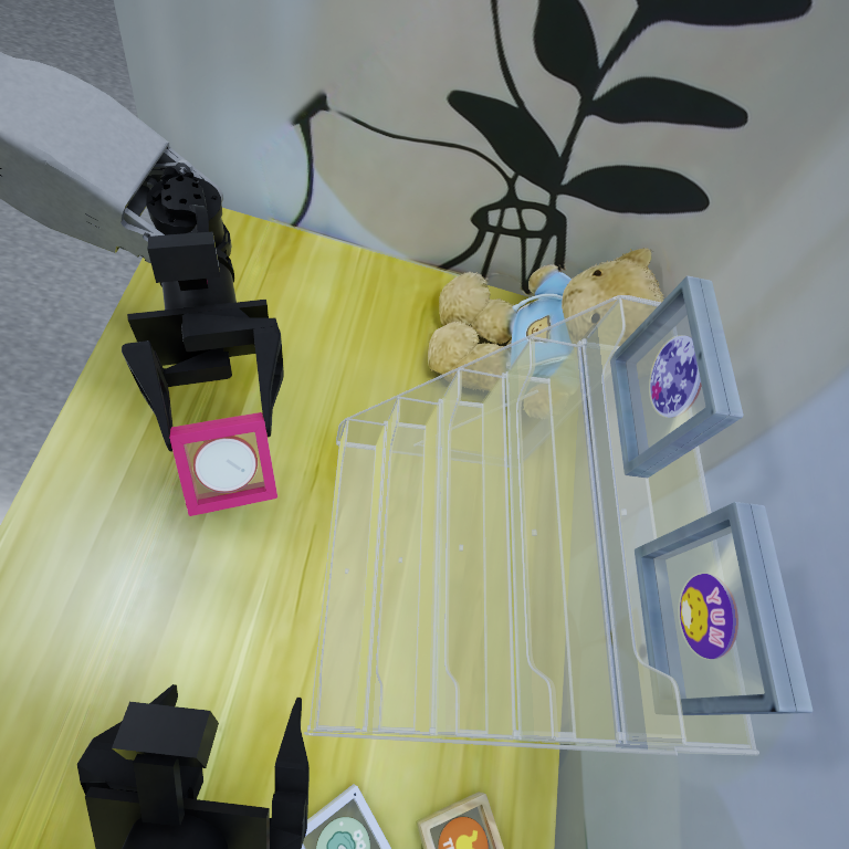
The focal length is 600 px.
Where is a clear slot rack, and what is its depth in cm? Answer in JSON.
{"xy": [436, 475], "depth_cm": 56.6}
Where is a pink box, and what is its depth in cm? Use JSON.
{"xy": [215, 481], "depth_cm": 46.3}
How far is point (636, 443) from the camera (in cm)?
45.4
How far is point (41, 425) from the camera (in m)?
1.357
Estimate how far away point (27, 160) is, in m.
0.453
